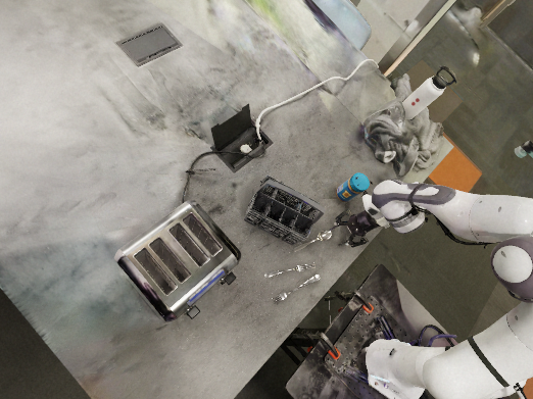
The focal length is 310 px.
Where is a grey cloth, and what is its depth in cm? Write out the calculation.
Location: (400, 141)
Edge pixels: (384, 105), (427, 169)
Size in the image = √((427 − 384)² + (169 − 105)²) = 77 px
Real size ≈ 35.9 cm
Distance = focal length × real size ÷ size in the image = 310 × 35.9 ÷ 77 = 144.5 cm
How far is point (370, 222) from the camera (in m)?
1.084
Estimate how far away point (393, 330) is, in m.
1.146
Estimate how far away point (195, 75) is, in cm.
128.4
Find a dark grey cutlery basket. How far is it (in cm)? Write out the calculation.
Location: (300, 222)
Edge pixels: (253, 196), (313, 227)
Size in the image = √((313 − 253)² + (227 − 196)²) = 68 px
Real size ≈ 23.2 cm
Distance = focal length × real size ÷ size in the image = 310 × 23.2 ÷ 68 = 105.8 cm
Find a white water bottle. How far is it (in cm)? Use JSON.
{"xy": [423, 99], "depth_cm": 139.4}
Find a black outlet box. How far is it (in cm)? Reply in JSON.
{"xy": [226, 135], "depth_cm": 120.4}
